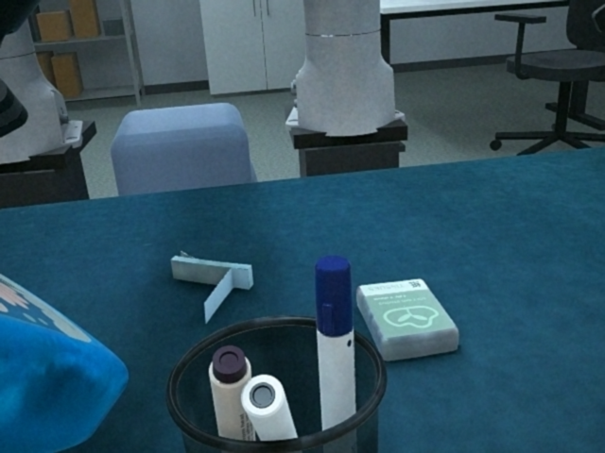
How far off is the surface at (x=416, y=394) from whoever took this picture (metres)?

The depth is 0.384 m.

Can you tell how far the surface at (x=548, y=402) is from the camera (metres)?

The depth is 0.371 m.

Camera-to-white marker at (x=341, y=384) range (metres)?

Close to 0.262 m.

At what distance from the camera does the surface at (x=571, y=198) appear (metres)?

I'd say 0.664 m.

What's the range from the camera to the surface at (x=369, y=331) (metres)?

Estimated at 0.452 m.

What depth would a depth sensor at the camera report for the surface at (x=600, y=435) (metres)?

0.344 m or so.

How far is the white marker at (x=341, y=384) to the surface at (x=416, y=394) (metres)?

About 0.139 m apart.

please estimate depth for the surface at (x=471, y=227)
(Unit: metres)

Its depth is about 0.609 m.

